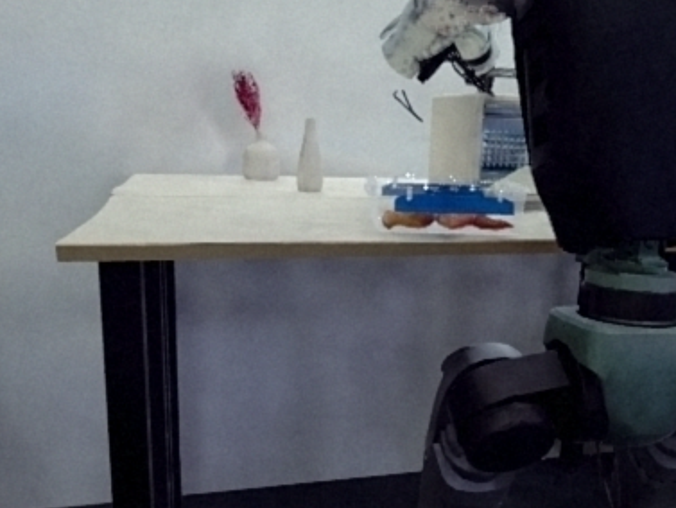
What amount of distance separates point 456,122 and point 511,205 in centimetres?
33.0

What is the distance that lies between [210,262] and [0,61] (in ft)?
1.87

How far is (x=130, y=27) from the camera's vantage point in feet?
4.60

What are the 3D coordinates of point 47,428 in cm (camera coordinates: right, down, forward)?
(-65.3, 39.6, 154.3)

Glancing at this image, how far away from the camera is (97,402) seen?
61.07 inches

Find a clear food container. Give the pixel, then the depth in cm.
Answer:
(390, 205), 81.1 cm

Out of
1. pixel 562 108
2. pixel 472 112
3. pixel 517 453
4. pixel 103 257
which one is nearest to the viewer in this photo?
pixel 562 108

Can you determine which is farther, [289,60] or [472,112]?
[289,60]

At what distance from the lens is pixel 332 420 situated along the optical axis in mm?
1669

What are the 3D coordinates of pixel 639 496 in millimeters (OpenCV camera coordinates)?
(362, 290, 755)

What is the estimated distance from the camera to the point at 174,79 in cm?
143.7

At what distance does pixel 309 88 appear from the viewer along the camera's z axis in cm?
148.9

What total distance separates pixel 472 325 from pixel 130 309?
109.0 cm

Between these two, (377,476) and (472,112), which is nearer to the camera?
(472,112)

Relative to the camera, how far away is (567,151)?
21.57 inches

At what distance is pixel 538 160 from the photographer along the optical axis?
1.963 feet

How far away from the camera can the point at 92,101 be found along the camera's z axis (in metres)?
1.42

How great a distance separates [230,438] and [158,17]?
38.22 inches

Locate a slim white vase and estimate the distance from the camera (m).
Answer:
(309,148), 1.198 m
